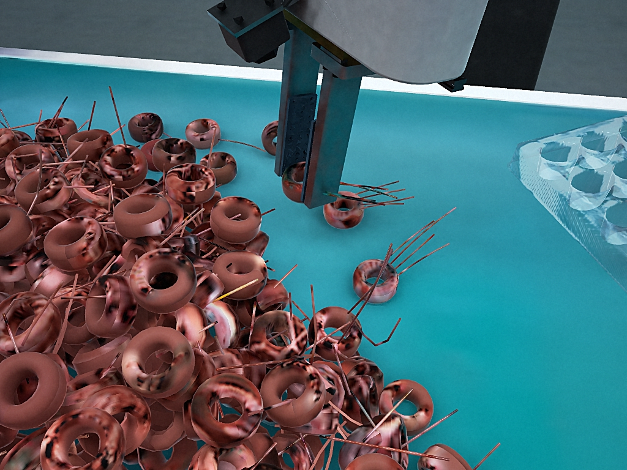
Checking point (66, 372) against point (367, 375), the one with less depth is point (66, 372).
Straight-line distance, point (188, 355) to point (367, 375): 9.3 centimetres.
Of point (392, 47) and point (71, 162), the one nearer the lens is point (392, 47).
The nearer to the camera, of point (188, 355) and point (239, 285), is point (188, 355).
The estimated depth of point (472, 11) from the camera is 21.2 centimetres.
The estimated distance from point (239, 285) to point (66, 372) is 8.1 centimetres.
